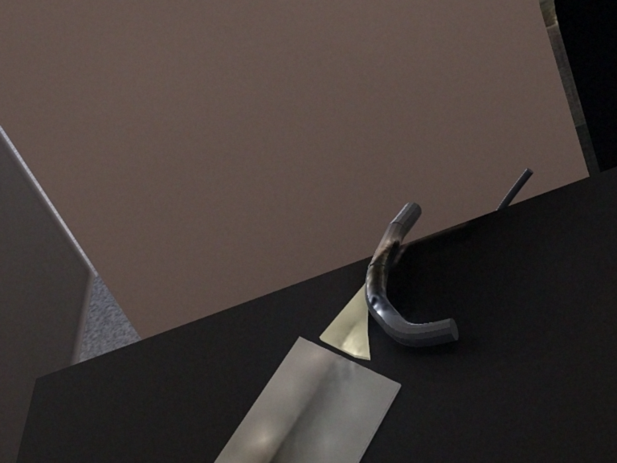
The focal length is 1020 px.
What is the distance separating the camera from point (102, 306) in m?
1.827

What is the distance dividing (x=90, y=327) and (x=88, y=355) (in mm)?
79

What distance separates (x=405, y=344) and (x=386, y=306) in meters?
0.027

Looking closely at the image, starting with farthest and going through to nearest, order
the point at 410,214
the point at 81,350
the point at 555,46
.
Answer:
the point at 81,350, the point at 555,46, the point at 410,214

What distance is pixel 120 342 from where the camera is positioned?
1.716 meters

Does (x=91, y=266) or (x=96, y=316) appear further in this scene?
(x=91, y=266)

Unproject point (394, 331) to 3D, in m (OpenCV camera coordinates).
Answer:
(0.044, 0.051, 0.521)

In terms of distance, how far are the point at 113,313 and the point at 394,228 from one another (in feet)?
4.182

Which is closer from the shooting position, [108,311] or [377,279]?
[377,279]

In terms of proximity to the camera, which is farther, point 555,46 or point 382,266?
point 555,46

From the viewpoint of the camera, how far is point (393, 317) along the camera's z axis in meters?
0.529

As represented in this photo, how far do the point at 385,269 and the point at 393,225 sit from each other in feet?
0.138

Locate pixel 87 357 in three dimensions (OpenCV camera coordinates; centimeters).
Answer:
(-37.0, 21.1, 171.8)

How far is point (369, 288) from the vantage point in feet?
1.808

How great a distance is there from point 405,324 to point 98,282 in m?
1.449

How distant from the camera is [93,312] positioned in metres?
1.824

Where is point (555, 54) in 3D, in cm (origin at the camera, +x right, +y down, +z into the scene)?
(18.5, -13.3, 76.7)

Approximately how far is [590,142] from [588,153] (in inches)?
0.40

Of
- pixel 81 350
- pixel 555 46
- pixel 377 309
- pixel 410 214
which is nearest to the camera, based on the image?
pixel 377 309

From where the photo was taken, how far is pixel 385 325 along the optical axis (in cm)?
52.9

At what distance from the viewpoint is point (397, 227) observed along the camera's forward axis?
23.34 inches

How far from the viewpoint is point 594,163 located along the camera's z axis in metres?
0.822

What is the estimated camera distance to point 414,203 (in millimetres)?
631
